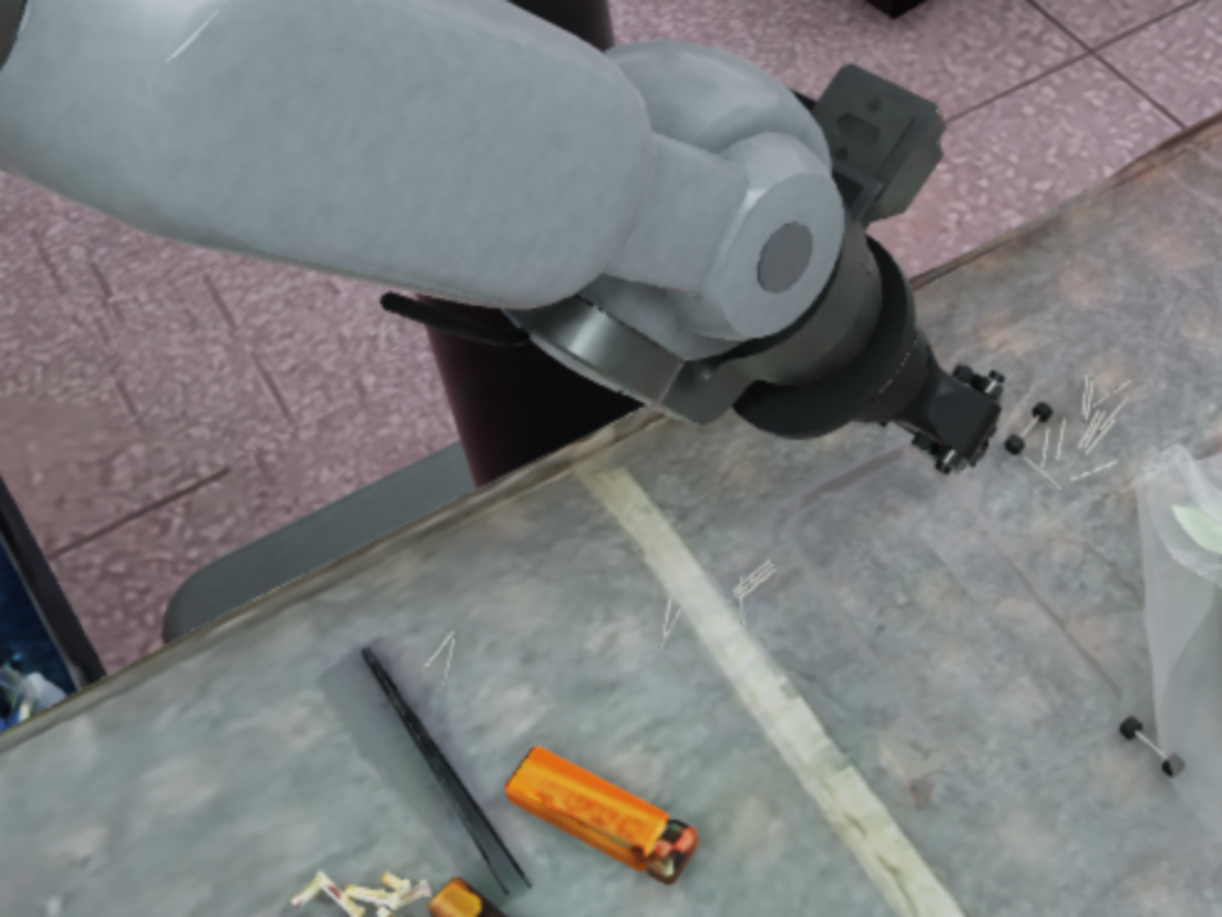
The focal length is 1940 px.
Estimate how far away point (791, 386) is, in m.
0.688
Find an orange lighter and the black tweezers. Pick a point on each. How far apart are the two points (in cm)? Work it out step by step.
Orange lighter: at (644, 848), depth ~ 77.6 cm
Black tweezers: at (391, 689), depth ~ 84.3 cm
Gap across the image ~ 12.3 cm
Depth gap = 84.3 - 77.6 = 6.7 cm
Total distance = sqrt(gap across the image**2 + depth gap**2) = sqrt(12.3**2 + 6.7**2) = 14.0 cm
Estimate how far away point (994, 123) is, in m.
2.137
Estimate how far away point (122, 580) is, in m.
1.841
